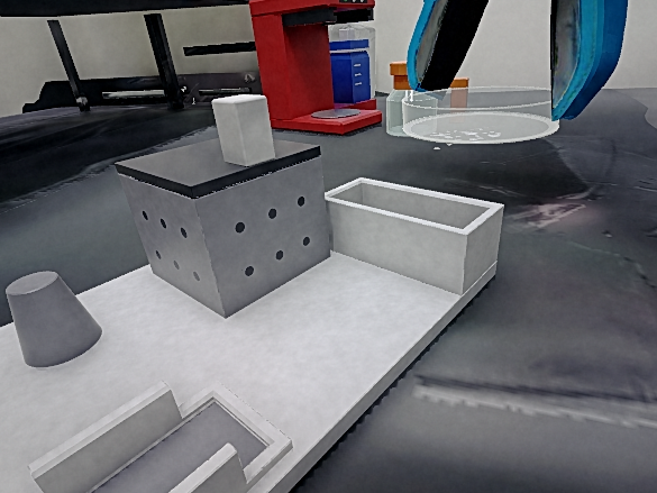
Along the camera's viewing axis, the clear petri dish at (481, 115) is 7.9 inches out.
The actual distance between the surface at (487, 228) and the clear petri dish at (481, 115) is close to 3.2 inches.
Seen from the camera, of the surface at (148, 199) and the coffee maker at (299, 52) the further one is the coffee maker at (299, 52).
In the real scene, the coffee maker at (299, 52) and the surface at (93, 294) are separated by 15.8 inches, point to point.
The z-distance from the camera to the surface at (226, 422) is 4.2 inches.
